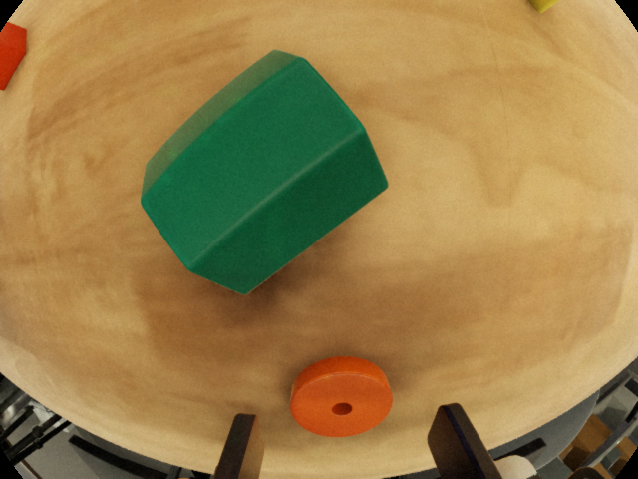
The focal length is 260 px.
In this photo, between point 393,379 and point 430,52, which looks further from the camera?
point 393,379

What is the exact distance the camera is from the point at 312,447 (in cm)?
9.8

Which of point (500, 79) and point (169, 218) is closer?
point (169, 218)

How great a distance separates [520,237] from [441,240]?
36 millimetres

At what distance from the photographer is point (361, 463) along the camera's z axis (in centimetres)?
10.1

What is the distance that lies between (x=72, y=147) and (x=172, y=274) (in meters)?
0.075

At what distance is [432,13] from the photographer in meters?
0.063

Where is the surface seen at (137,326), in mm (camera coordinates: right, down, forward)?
(-75, 36, 85)

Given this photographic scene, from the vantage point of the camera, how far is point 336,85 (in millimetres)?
69

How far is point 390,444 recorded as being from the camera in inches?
3.86

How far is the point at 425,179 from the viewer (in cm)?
7.5

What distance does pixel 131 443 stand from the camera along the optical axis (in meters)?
0.105

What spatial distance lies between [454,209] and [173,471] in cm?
31.1

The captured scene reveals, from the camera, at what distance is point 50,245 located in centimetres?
7.9

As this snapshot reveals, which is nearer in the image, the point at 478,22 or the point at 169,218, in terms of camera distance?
the point at 169,218

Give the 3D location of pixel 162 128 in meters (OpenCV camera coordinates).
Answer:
(-0.052, -0.037, 0.071)

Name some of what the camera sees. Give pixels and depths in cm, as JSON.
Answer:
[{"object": "orange ring", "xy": [345, 405], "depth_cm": 8.5}, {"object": "green block", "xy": [233, 154], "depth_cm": 3.7}]

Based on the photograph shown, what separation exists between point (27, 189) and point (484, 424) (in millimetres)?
276
